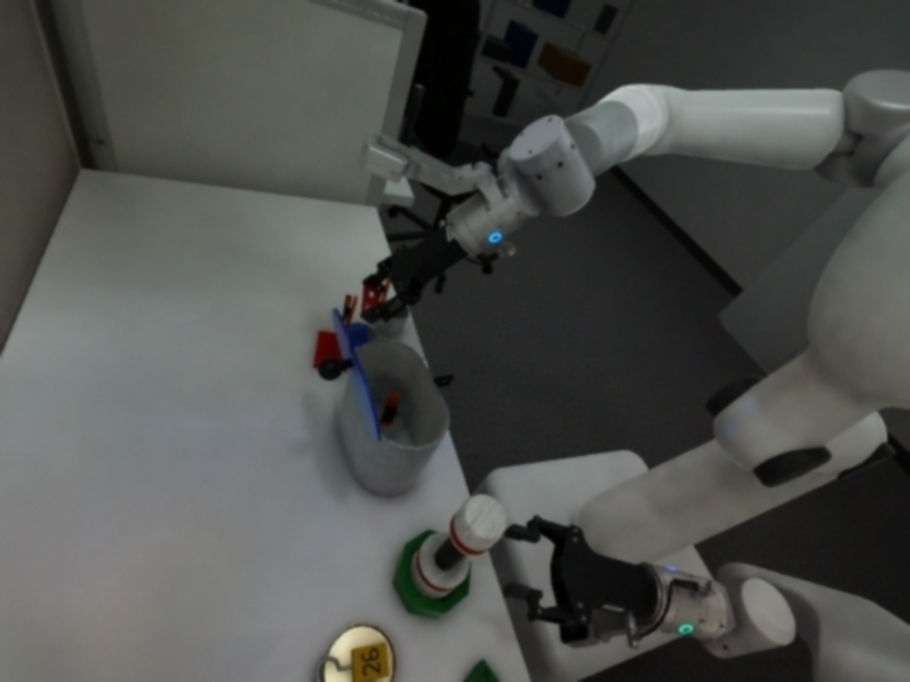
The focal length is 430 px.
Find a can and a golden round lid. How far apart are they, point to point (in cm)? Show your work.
Can: at (404, 463), depth ≈ 46.0 cm
Golden round lid: at (351, 638), depth ≈ 41.4 cm
Gap in the image plane ≈ 16.0 cm
Depth gap = 46.0 - 41.4 = 4.6 cm
Total distance = √(gap in the image plane² + depth gap²) = √(16.0² + 4.6²) = 16.6 cm
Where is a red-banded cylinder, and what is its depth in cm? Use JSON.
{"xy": [451, 553], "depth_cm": 39.7}
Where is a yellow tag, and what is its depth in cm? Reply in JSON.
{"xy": [377, 658], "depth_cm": 40.3}
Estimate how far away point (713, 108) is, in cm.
60.5
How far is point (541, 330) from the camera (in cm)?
208.6
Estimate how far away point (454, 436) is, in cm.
150.9
